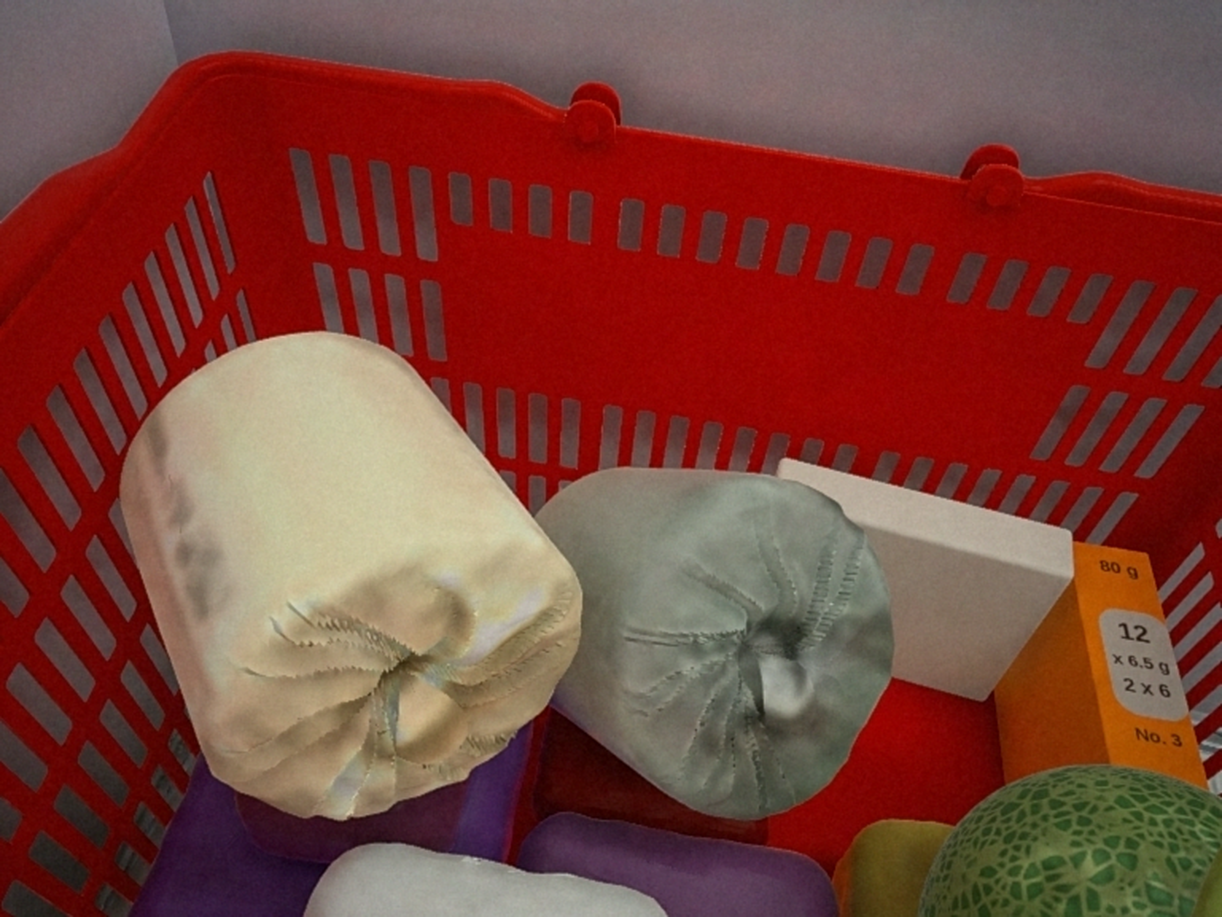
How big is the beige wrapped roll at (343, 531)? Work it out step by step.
Physical size ≈ 14.0 cm
Endpoints: (275, 337), (433, 789)
Size in the image = √((433 - 275)² + (789 - 337)²) = 479 px
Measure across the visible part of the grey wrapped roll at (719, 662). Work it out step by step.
Physical size ≈ 11.0 cm
Endpoints: (705, 469), (732, 818)
Size in the image = √((732 - 705)² + (818 - 469)²) = 350 px
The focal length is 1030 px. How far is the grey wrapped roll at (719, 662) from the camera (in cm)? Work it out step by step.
Depth = focal length · physical size / size in the image = 1030 · 11.0 / 350 = 32.4 cm
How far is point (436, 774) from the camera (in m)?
0.288
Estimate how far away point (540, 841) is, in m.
0.367
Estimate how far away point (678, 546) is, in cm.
31.3
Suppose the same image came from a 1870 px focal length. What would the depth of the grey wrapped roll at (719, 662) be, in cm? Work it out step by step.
Depth = focal length · physical size / size in the image = 1870 · 11.0 / 350 = 58.8 cm
